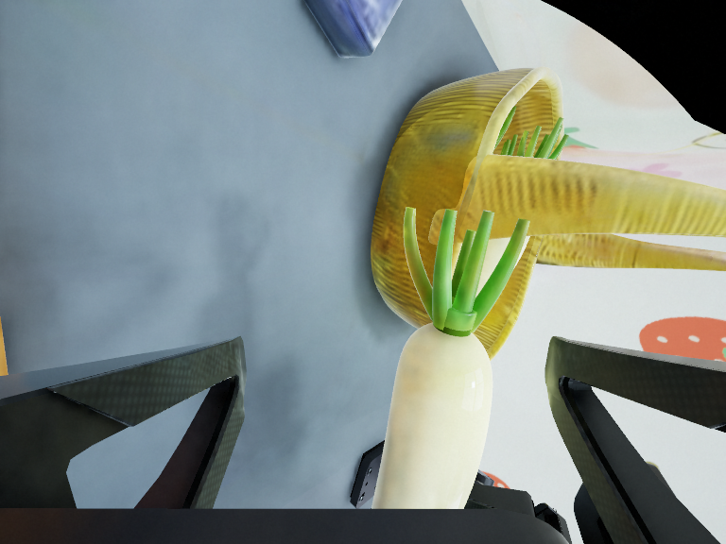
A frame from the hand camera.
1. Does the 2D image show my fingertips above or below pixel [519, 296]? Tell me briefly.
The fingertips appear below pixel [519, 296] in the 2D image.
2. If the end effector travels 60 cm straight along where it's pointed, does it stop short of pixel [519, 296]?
no
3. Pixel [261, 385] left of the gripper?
yes
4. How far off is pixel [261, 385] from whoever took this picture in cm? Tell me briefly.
Approximately 27.1 cm.
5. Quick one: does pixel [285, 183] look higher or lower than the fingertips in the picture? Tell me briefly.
Pixel [285, 183] is higher in the picture.
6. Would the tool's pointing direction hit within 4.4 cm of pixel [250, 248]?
no
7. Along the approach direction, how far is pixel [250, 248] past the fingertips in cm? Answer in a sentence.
That'd be 13.0 cm.
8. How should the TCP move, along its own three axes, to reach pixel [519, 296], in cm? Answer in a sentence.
It's 17.6 cm right, 9.7 cm down and 30.8 cm forward in the gripper's frame.
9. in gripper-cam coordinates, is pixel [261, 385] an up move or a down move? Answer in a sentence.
Nudge it down.
